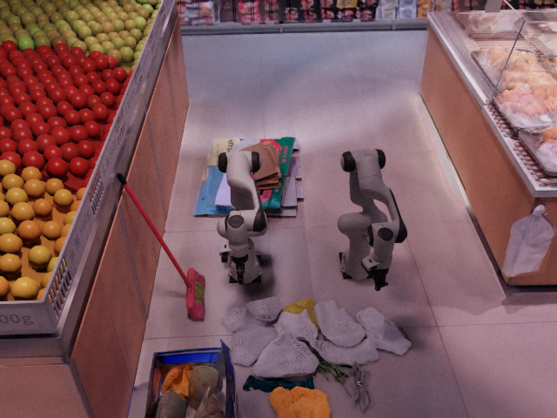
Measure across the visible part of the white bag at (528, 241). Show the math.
Physical span ≈ 20.3 cm
Opposite edges: (509, 237), (552, 247)
Apparent span = √((552 − 509)² + (247 − 237)²) = 44 px
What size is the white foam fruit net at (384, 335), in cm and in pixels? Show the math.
Physical span ≈ 30.1 cm
Opposite edges: (361, 310), (402, 354)
Apparent span = √((402 − 361)² + (354 − 310)²) = 60 px
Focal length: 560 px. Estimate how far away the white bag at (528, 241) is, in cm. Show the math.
Distance from the camera = focal length × physical span / apparent span = 560 × 20.3 / 44 = 258.4 cm
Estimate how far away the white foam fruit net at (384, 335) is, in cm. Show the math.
Distance from the camera = focal length × physical span / apparent span = 560 × 30.1 / 60 = 280.9 cm
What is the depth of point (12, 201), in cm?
191.8
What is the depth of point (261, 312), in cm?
274.7
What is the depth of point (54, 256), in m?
1.901
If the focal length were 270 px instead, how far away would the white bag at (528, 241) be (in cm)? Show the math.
Distance from the camera = focal length × physical span / apparent span = 270 × 20.3 / 44 = 124.6 cm
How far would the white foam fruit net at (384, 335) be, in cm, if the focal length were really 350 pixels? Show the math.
Distance from the camera = focal length × physical span / apparent span = 350 × 30.1 / 60 = 175.6 cm
